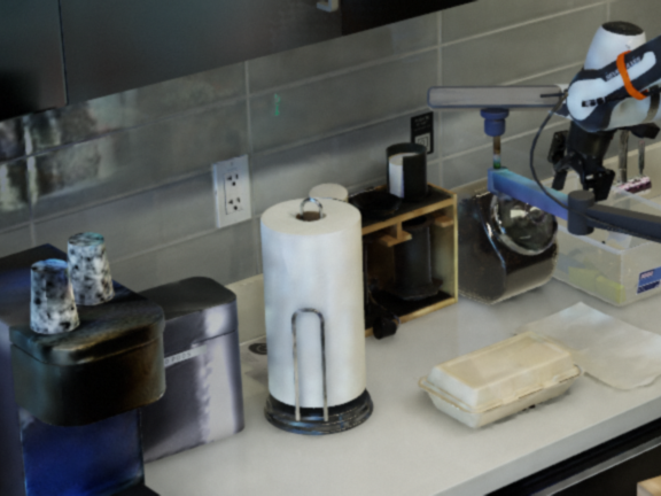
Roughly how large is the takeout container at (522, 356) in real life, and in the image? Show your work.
Physical size: about 22.4 cm
Edge pixels: (435, 404), (570, 351)
Size in the image = sqrt((570 - 435)^2 + (404 - 351)^2) = 145 px
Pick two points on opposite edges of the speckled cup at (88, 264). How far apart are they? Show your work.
Physical size: about 9.9 cm
Edge pixels: (82, 233), (96, 305)
Size in the image = sqrt((96 - 82)^2 + (305 - 233)^2) = 73 px
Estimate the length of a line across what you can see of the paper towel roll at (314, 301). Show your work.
Physical size: about 14.6 cm
Edge pixels: (265, 304), (363, 300)
Size in the image = sqrt((363 - 265)^2 + (304 - 300)^2) = 98 px
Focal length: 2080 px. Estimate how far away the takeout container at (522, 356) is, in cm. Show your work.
Distance = focal length * physical size / size in the image = 2080 * 22.4 / 145 = 321.3 cm
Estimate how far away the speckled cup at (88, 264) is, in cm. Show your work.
Distance = focal length * physical size / size in the image = 2080 * 9.9 / 73 = 282.1 cm
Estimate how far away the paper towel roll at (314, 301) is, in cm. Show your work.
Distance = focal length * physical size / size in the image = 2080 * 14.6 / 98 = 309.9 cm
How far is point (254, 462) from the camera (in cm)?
304.9
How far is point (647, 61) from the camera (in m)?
3.199
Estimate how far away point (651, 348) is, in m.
3.360
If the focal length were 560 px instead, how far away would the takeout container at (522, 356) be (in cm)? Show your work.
Distance = focal length * physical size / size in the image = 560 * 22.4 / 145 = 86.5 cm
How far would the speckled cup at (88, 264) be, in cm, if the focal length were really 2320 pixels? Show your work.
Distance = focal length * physical size / size in the image = 2320 * 9.9 / 73 = 314.6 cm
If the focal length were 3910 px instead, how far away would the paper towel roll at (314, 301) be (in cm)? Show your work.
Distance = focal length * physical size / size in the image = 3910 * 14.6 / 98 = 582.5 cm
